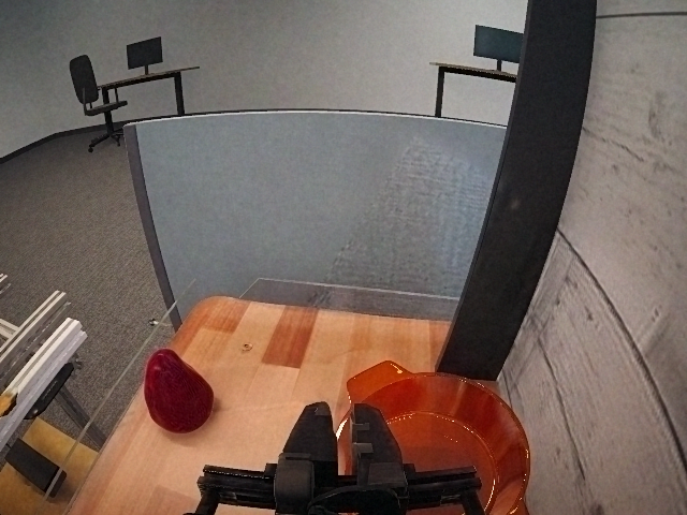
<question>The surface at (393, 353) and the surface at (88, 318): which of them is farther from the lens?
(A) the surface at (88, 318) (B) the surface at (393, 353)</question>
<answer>(A)</answer>
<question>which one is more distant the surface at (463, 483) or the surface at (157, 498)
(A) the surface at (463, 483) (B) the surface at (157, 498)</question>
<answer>(B)</answer>
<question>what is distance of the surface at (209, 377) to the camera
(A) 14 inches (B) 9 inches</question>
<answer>(B)</answer>
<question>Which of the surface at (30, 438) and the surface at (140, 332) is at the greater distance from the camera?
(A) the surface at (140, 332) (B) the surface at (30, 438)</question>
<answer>(A)</answer>
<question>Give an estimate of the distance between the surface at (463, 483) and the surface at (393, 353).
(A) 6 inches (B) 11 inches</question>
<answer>(A)</answer>
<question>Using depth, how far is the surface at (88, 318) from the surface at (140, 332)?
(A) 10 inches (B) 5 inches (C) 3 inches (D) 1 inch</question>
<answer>(A)</answer>
